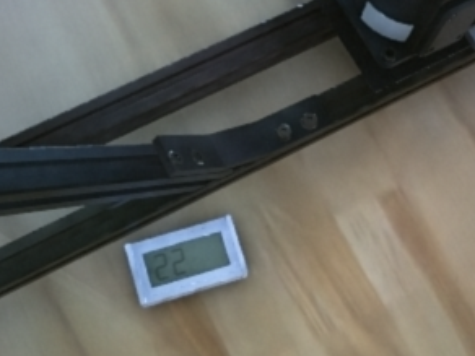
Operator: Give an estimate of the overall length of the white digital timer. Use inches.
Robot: 2.3 in
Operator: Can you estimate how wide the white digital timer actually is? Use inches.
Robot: 1.4 in
